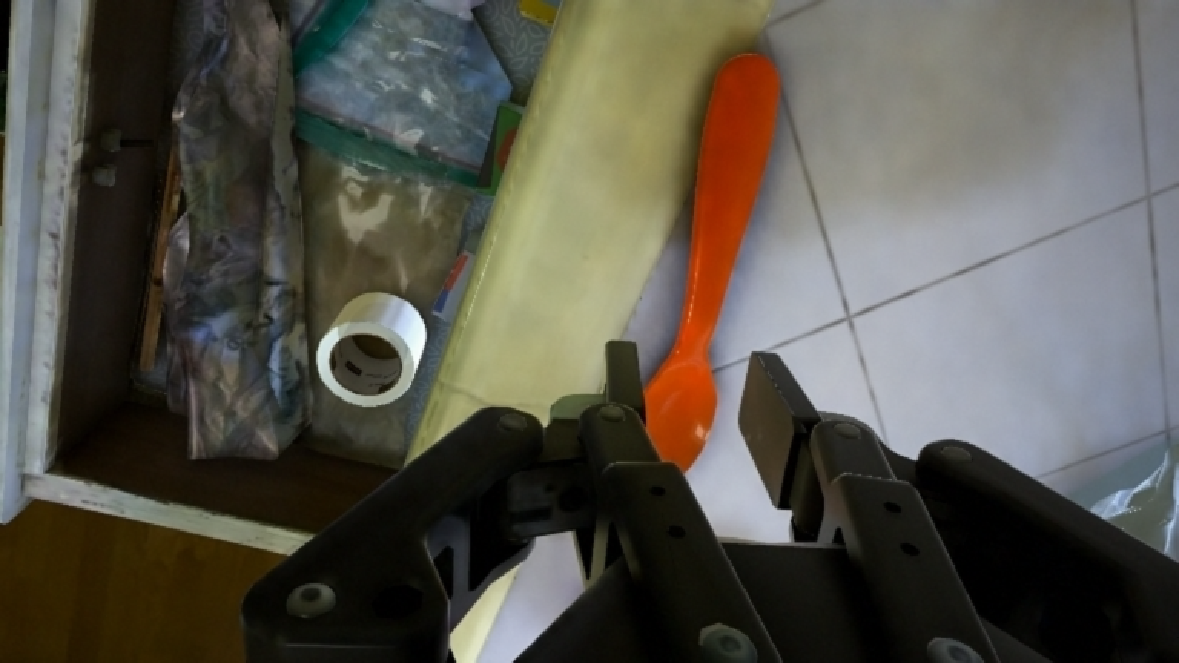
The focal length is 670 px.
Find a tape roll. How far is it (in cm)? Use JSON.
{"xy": [340, 372], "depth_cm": 41.5}
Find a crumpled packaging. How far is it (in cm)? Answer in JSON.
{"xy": [218, 298], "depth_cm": 39.1}
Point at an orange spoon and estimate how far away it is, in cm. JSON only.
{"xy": [746, 94], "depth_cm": 20.8}
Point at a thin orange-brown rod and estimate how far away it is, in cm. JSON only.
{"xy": [166, 217], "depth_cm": 40.1}
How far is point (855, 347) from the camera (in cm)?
25.6
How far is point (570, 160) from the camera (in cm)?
21.2
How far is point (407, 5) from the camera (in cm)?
37.2
